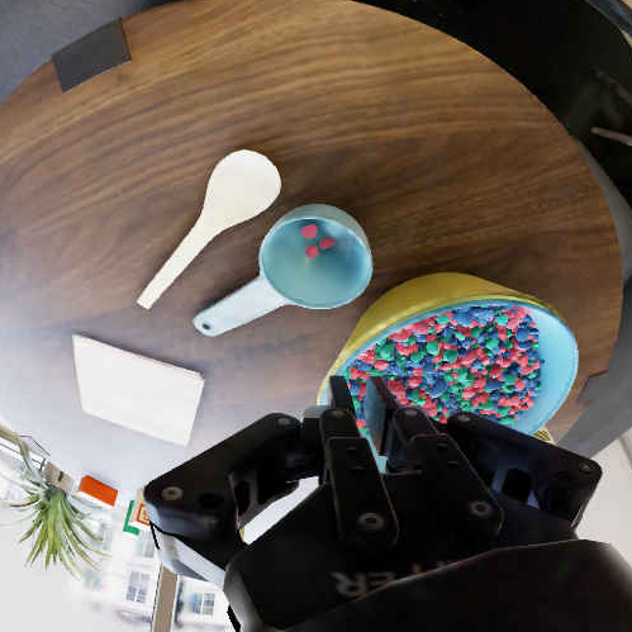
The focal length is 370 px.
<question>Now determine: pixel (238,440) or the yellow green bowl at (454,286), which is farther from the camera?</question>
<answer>the yellow green bowl at (454,286)</answer>
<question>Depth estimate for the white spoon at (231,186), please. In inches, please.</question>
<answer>7.8 inches</answer>
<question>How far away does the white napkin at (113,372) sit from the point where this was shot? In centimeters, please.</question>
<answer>29.8 centimeters</answer>
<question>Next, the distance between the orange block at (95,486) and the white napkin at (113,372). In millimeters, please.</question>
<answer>308 millimeters</answer>
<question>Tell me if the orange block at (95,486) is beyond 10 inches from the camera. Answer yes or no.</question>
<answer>yes</answer>
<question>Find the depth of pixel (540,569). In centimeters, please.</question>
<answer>3.1 centimeters</answer>
